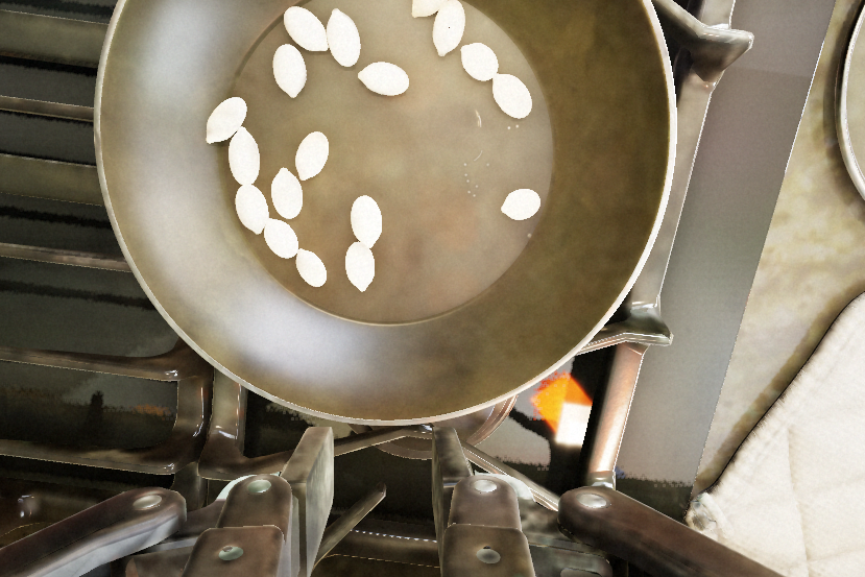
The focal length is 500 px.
> wrist camera vertical offset from the tool axis to the pumpkin seed at 361,226
7.0 cm up
> Depth reading at the pumpkin seed at 361,226?
Roughly 21.3 cm
> To grab the frying pan at 435,332, do I steer left or right?
Right
> Compute the distance along the gripper's forward axis from the finger tips to the frying pan at 435,332.
Roughly 8.3 cm
> In the wrist cam, what up/down offset separates the end effector's pointing axis from the frying pan at 435,332?
2.4 cm up
